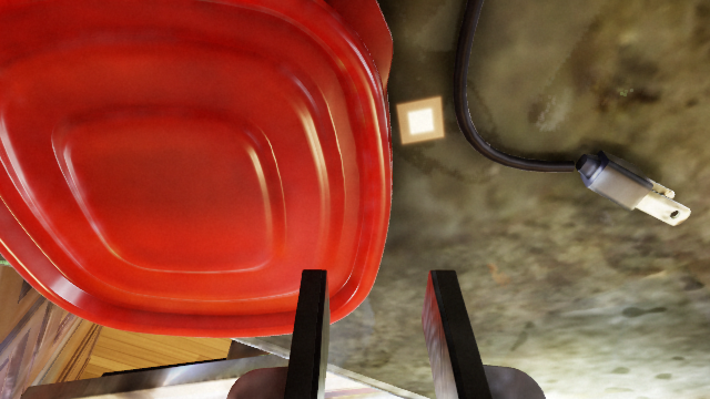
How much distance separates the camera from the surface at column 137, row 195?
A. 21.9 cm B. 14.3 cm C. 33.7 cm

B

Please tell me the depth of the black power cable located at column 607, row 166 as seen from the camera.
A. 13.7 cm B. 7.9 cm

A

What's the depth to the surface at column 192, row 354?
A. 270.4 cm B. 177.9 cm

B

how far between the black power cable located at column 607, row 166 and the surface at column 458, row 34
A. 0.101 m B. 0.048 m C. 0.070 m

C

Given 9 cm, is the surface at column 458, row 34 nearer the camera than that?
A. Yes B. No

B

